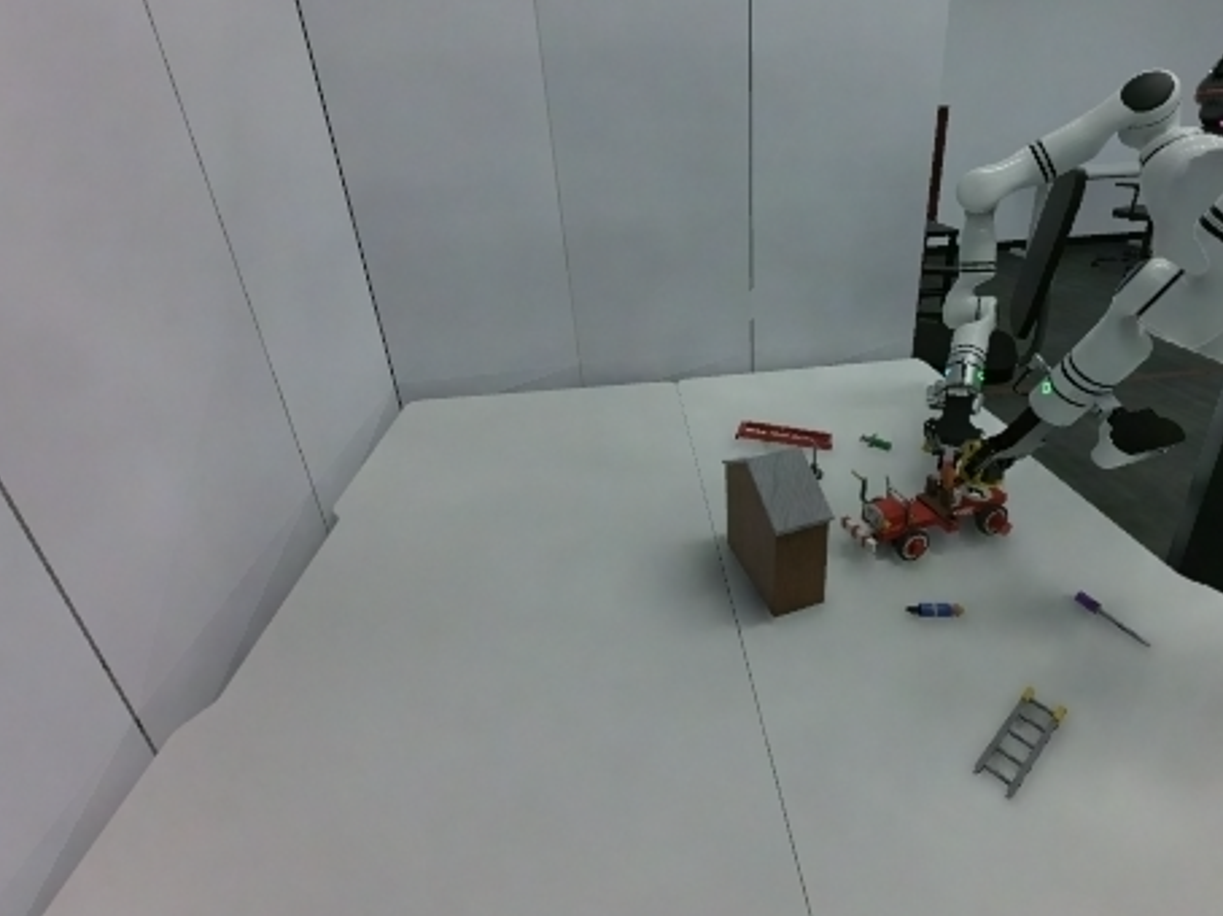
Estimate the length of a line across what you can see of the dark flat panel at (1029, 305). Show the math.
Actual size ~ 69.4 cm
Endpoints: (997, 384), (1085, 172)
Size in the image = sqrt((1085 - 997)**2 + (384 - 172)**2) = 230 px
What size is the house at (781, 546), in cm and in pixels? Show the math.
Actual size ~ 19.9 cm
Endpoints: (776, 450), (786, 614)
Size in the image = sqrt((786 - 776)**2 + (614 - 450)**2) = 164 px
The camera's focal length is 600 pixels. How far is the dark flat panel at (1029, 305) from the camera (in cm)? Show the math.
Depth = focal length * actual size / size in the image = 600 * 69.4 / 230 = 181.0 cm
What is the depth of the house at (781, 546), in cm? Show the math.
Depth = focal length * actual size / size in the image = 600 * 19.9 / 164 = 72.8 cm
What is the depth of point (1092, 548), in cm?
82.7
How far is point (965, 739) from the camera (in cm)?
58.6
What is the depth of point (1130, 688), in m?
0.630
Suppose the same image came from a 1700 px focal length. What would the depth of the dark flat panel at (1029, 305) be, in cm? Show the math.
Depth = focal length * actual size / size in the image = 1700 * 69.4 / 230 = 513.0 cm
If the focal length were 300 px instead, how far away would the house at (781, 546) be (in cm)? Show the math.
Depth = focal length * actual size / size in the image = 300 * 19.9 / 164 = 36.4 cm
